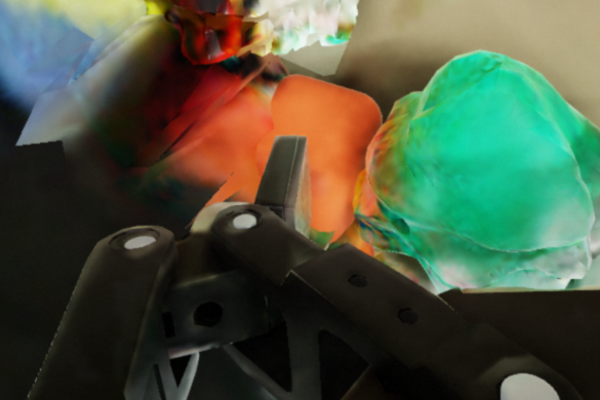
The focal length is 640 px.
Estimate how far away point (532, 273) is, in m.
0.178
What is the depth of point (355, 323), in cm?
8.4
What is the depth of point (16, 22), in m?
0.142
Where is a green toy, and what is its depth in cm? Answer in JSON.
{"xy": [474, 170], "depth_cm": 14.9}
